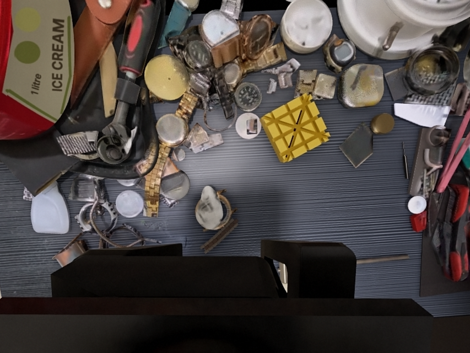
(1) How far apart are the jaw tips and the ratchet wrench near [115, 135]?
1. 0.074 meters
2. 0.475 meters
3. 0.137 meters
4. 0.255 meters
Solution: 3
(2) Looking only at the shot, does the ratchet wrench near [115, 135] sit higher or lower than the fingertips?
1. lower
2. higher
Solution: 2
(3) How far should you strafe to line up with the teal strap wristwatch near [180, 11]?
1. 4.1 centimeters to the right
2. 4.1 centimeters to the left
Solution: 2
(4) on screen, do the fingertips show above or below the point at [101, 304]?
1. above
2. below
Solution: 1
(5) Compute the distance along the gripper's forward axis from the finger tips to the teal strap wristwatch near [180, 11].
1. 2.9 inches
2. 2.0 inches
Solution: 1
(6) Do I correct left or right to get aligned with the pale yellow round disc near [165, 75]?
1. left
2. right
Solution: 1
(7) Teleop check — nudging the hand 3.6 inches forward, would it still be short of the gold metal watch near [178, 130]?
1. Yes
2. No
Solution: 2
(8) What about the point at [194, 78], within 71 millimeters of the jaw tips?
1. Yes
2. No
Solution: 2
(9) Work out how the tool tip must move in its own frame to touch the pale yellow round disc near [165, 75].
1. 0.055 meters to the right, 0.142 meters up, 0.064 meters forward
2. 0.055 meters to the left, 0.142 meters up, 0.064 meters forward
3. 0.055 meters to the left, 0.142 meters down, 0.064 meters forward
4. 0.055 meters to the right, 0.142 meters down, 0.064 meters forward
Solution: 2
